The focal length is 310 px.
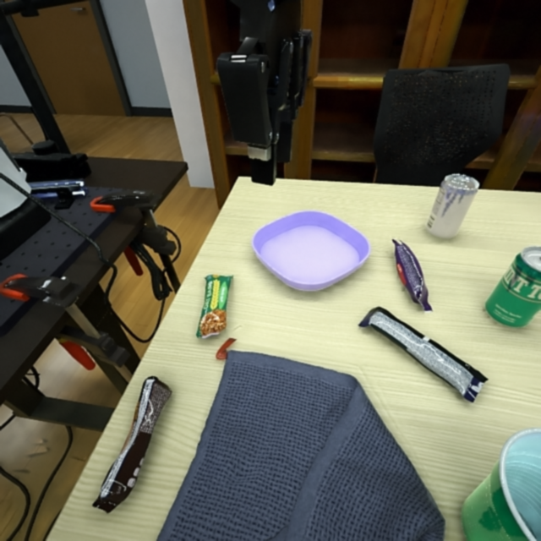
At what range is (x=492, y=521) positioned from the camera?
223mm

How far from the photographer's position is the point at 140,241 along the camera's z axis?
527 millimetres

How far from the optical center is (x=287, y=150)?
0.976 ft

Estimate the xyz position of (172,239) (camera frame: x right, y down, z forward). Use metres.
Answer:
(-0.569, -0.178, 1.780)

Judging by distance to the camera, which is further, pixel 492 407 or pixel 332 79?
pixel 332 79

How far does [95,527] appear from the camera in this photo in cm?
28.2

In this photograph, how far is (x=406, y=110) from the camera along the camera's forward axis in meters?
1.095

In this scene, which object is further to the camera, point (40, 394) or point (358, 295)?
point (40, 394)

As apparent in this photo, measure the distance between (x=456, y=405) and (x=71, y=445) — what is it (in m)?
1.142

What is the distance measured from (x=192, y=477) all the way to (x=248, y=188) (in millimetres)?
593

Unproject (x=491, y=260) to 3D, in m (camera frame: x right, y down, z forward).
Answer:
(0.383, -0.017, 0.533)

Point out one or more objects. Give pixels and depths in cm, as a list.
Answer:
- black silver snack bar [435,362]: 37.6 cm
- white drink can [456,190]: 51.4 cm
- brown wrapped candy bar [158,392]: 34.9 cm
- green snack package [213,308]: 43.5 cm
- black chair [413,172]: 124.0 cm
- purple container [302,237]: 58.7 cm

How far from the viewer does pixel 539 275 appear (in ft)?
1.201

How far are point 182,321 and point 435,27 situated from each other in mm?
1280

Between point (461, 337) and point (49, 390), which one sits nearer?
point (461, 337)

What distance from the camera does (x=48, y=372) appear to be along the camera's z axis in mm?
1186

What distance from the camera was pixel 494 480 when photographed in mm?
219

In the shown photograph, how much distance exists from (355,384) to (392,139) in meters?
1.047
